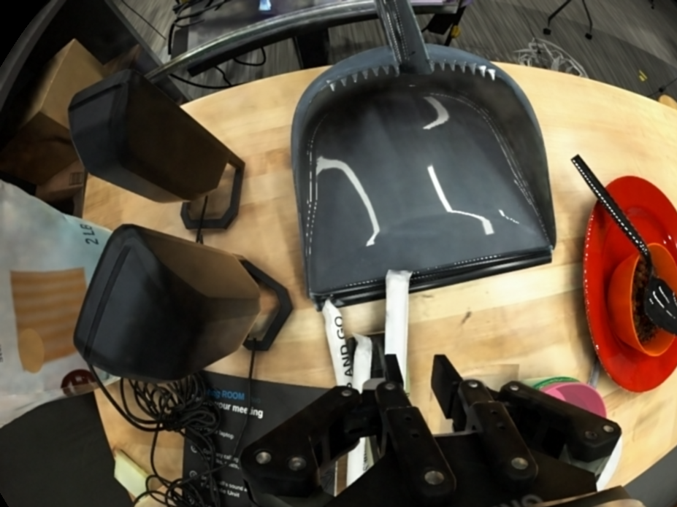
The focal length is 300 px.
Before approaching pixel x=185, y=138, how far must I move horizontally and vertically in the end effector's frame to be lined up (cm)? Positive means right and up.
(-14.8, 14.5)
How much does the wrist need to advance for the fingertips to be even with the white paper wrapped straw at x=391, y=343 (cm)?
5.5
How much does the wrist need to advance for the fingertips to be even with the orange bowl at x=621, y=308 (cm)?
4.8
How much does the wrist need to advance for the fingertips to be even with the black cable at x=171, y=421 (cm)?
2.3
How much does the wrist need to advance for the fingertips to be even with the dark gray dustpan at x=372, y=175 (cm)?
10.9
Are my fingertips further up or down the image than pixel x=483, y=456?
up
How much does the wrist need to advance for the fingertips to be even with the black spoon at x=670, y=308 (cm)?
3.3
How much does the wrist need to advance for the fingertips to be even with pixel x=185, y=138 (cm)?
1.6
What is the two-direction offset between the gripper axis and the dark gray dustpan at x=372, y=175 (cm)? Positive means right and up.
(-2.1, 12.9)
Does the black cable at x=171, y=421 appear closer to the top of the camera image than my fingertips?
no
